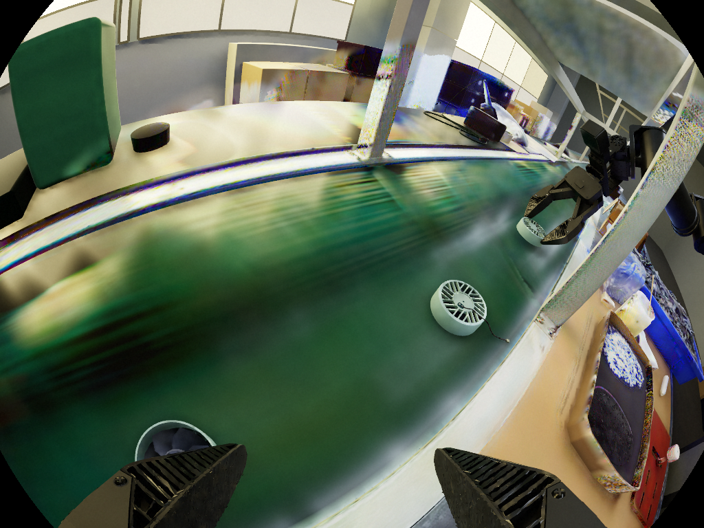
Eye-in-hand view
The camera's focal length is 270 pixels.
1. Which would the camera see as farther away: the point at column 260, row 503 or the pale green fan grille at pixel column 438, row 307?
The pale green fan grille at pixel column 438, row 307.
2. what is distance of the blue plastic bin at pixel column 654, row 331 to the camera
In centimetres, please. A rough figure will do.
~34 centimetres.
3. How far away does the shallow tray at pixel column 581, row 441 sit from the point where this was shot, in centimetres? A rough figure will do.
~17 centimetres.
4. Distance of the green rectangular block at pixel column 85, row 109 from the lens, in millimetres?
~235 millimetres.
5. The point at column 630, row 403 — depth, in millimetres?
~206 millimetres.
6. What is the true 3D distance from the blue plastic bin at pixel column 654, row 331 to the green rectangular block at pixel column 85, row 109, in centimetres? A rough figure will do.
~119 centimetres.
